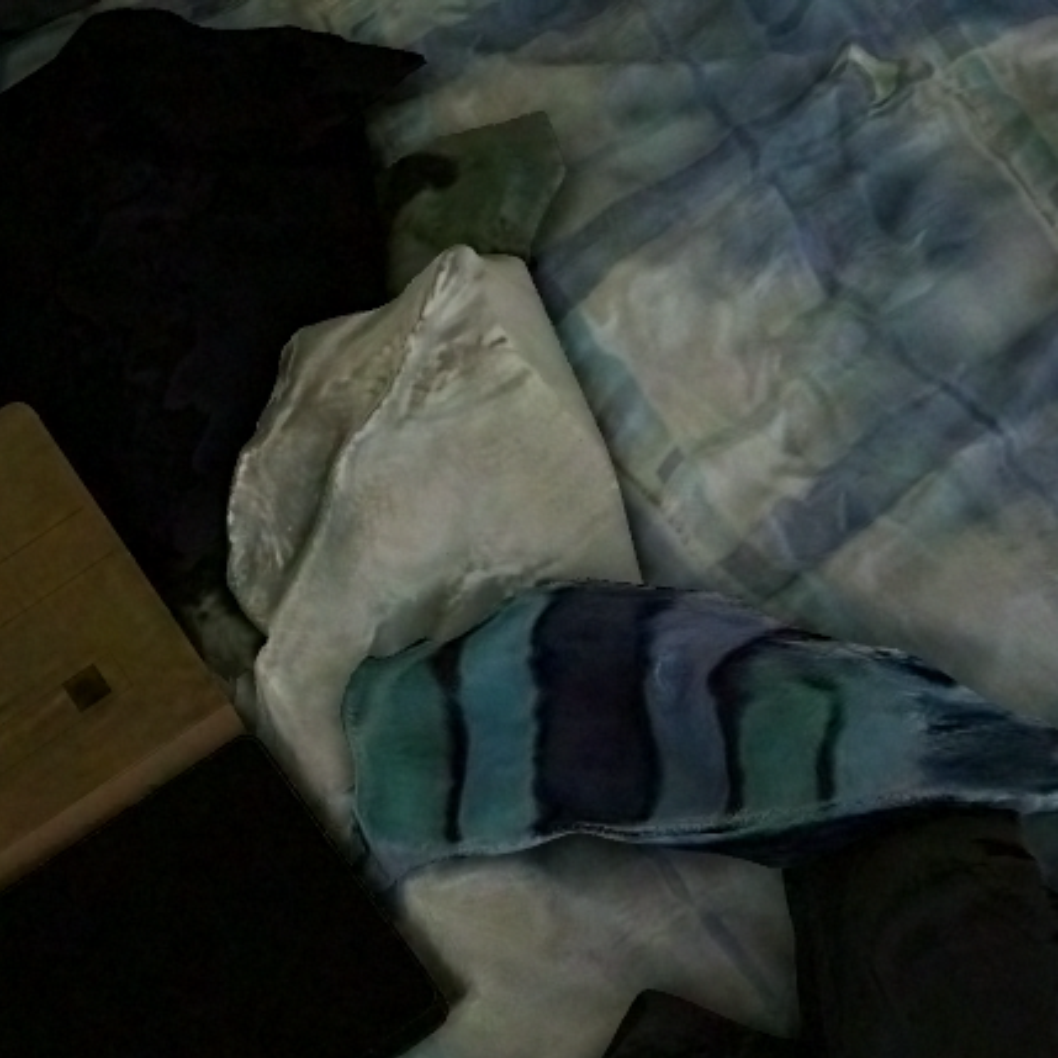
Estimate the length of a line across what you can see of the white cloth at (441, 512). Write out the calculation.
True span ≈ 23.9 cm
Endpoints: (249, 618), (598, 426)
Span in the image = sqrt((598 - 249)^2 + (618 - 426)^2) = 398 px
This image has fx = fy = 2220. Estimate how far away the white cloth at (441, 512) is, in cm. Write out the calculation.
Distance = focal length * true span / span in the image = 2220 * 23.9 / 398 = 133.3 cm
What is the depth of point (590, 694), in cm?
124.6
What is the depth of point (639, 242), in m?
1.384
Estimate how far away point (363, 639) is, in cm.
131.2
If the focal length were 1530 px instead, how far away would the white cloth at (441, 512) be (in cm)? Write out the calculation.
Distance = focal length * true span / span in the image = 1530 * 23.9 / 398 = 91.9 cm
